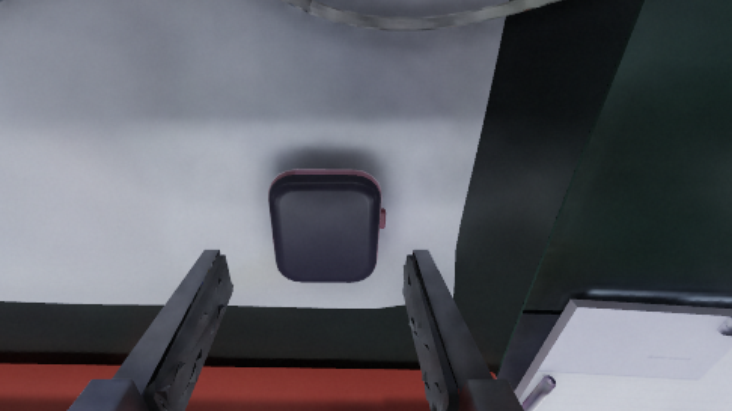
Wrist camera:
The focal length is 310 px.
Of the two, the watch at (332,207) and the cable at (359,18), which is closest to the camera?
(A) the watch (B) the cable
B
Is the distance from the camera to the surface at (220,73) smaller than the distance from the camera to the surface at (555,363)?
(A) Yes (B) No
A
Which is at a greater distance from the camera, the surface at (365,307) or the surface at (20,5)?
(A) the surface at (20,5) (B) the surface at (365,307)
B
Find the real distance, not the image one, between the cable at (359,18) and the surface at (115,83).
(A) 4 cm (B) 8 cm
B
Based on this photo, what's the distance between the surface at (365,307) and the watch at (332,207)?
(A) 6 cm (B) 9 cm (C) 4 cm (D) 3 cm
A
The surface at (401,205) — depth?
(A) 6 cm (B) 22 cm (C) 3 cm (D) 12 cm
D
How far is the surface at (115,83) from me, looking through this camera?
(A) 80 cm (B) 38 cm (C) 18 cm (D) 8 cm
D
Distance of the surface at (683,405) from camera < 16 cm?
(A) No (B) Yes
A
